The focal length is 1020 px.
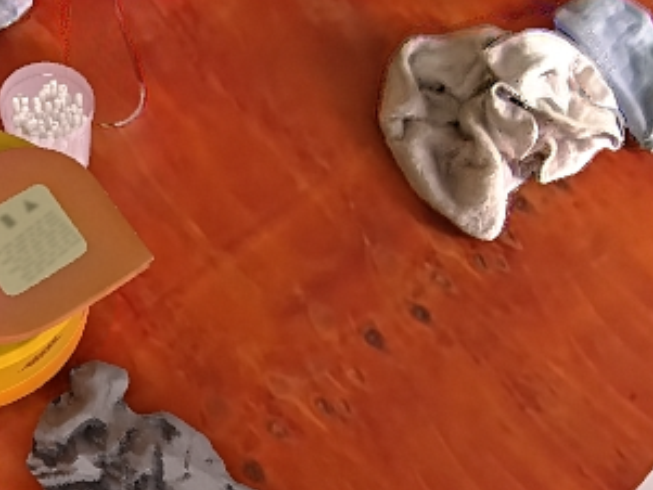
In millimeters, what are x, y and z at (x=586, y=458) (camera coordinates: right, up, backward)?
(175, -143, -684)

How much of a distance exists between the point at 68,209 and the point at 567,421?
1.173 feet

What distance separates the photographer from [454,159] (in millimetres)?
731

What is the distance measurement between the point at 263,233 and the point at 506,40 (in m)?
0.23

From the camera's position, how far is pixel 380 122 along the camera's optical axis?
0.75 m

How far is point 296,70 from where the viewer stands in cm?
75.8

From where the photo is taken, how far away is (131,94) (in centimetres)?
72.3

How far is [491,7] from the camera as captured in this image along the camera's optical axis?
32.34 inches

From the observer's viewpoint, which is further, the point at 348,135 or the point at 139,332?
the point at 348,135

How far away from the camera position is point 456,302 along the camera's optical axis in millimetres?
710

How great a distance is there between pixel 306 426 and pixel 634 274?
27.4 centimetres

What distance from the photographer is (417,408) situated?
67.4 cm

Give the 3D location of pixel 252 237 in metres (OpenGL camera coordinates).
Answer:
(-0.049, 0.006, -0.698)

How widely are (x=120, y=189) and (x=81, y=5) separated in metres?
0.15

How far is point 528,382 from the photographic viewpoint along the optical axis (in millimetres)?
697

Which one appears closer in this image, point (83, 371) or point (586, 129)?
point (83, 371)

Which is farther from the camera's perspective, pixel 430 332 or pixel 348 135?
pixel 348 135
